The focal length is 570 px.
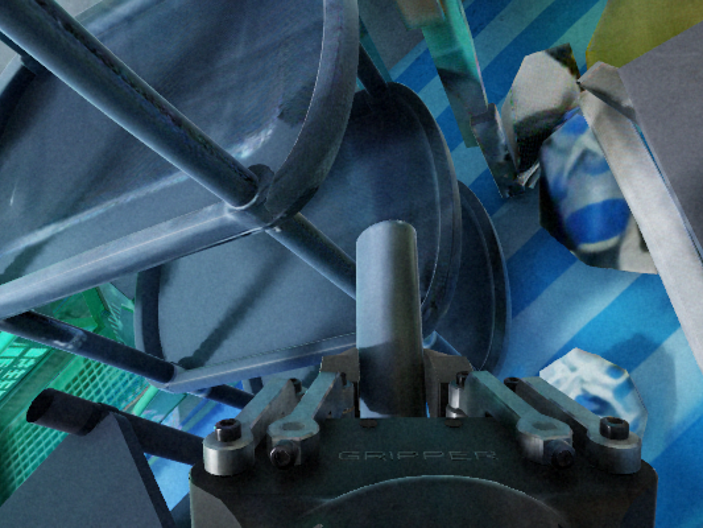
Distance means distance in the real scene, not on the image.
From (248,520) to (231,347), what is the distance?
57.4 centimetres

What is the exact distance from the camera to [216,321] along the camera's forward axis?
0.687 meters

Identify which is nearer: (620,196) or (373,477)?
(373,477)

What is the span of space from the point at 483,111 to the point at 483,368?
0.330 metres

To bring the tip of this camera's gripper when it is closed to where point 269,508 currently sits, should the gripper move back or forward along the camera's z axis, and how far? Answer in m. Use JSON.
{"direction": "back", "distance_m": 0.129}

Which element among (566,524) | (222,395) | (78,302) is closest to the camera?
(566,524)

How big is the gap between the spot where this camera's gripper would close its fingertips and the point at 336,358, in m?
0.043

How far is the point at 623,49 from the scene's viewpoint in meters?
0.797

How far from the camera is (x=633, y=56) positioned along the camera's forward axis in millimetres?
794

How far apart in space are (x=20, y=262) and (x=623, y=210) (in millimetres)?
654

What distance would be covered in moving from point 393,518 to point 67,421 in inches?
17.80

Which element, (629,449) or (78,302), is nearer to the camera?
(629,449)

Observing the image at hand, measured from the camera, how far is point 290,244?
1.303 ft

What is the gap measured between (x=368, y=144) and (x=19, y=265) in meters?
0.391

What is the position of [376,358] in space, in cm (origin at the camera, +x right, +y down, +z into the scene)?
(0.9, 3.4, 20.6)

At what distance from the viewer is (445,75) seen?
0.703m

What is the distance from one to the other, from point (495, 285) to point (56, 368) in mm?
842

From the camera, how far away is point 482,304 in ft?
2.527

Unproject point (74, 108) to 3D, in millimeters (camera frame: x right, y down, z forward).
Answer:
(-268, -150, 551)

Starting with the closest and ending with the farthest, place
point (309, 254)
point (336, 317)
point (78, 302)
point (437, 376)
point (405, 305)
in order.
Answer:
point (437, 376)
point (405, 305)
point (309, 254)
point (336, 317)
point (78, 302)

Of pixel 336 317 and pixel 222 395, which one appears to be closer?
pixel 336 317

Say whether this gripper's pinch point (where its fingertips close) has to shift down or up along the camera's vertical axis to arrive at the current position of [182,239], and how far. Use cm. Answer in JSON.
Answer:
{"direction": "up", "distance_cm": 5.2}

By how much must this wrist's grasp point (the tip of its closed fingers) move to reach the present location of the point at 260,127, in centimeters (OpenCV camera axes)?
(-8.0, -13.3, 17.5)

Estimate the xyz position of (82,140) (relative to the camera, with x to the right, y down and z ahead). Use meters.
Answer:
(-0.245, -0.112, 0.518)

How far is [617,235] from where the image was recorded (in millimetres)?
687

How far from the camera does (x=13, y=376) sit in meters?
0.710

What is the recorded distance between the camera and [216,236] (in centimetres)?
37.6
